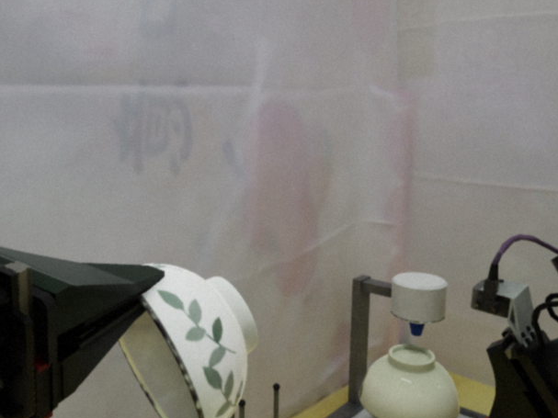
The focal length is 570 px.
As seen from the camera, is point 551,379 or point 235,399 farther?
point 551,379

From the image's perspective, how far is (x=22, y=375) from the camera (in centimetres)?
23.1

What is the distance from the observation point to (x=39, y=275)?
0.806 ft

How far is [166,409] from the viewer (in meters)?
0.363

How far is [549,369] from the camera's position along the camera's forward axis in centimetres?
56.0

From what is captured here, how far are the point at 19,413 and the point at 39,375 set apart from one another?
0.066 feet

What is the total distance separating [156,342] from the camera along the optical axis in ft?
1.246

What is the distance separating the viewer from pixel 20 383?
233 mm

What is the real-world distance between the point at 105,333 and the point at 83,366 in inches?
0.72

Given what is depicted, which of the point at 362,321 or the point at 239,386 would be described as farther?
the point at 362,321

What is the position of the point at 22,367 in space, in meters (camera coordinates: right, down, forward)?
(-0.106, 0.066, 0.229)

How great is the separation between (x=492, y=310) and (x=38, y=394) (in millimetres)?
469

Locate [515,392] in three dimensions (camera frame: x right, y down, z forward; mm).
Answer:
(232, 181, 569)

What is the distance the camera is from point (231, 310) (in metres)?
0.326

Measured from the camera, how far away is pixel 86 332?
26.5 cm

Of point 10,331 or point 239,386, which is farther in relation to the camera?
point 239,386

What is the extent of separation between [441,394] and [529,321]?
0.407ft
